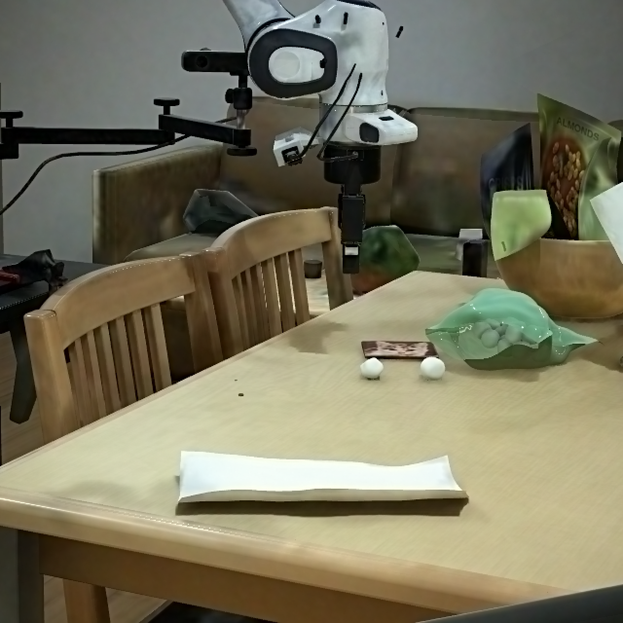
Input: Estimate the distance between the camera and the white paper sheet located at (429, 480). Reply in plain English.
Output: 172 cm from the camera.
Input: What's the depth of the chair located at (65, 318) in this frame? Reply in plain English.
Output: That's 208 cm.
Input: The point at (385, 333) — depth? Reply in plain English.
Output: That's 239 cm.
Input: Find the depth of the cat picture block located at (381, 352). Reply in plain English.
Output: 225 cm.
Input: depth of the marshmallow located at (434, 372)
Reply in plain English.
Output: I'd estimate 214 cm.
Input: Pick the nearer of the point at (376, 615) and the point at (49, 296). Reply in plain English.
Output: Pretty sure it's the point at (376, 615).
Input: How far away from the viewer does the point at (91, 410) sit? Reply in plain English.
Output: Roughly 219 cm from the viewpoint.
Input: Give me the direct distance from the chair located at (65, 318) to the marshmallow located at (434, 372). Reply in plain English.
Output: Close to 47 cm.
